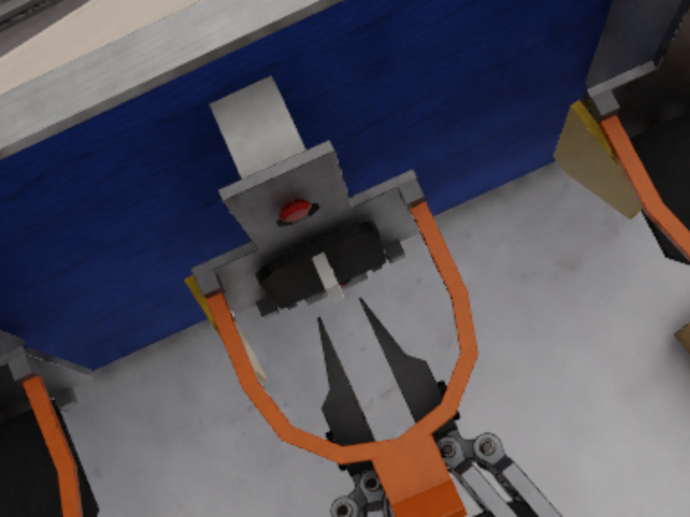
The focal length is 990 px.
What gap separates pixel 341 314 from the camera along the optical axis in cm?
55.8

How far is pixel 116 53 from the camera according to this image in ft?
0.948

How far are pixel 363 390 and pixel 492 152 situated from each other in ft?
0.493

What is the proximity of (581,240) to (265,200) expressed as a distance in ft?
0.969

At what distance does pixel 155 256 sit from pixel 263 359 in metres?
0.149

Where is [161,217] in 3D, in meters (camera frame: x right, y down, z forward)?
(-0.071, -0.016, 0.385)

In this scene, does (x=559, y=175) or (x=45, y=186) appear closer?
(x=45, y=186)

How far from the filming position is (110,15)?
63.9 centimetres

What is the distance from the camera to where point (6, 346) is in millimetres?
422

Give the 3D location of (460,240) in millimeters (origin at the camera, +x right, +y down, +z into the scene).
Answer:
(65, -10, 562)

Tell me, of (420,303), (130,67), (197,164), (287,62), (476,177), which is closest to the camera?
(130,67)

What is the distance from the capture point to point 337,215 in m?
0.347

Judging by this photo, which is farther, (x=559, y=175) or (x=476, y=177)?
(x=559, y=175)

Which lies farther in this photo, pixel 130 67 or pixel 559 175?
pixel 559 175

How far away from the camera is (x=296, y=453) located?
541mm

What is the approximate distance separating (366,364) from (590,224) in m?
0.146

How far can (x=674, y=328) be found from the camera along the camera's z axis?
0.539 meters

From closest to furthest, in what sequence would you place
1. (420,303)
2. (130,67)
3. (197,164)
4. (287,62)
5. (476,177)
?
(130,67)
(287,62)
(197,164)
(476,177)
(420,303)

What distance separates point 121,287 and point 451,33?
0.617 feet

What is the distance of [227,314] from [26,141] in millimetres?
94

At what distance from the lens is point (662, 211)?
33.9 cm

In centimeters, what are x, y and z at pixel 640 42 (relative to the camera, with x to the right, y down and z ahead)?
(10.7, -7.8, 37.0)

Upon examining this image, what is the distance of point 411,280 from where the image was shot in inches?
22.01
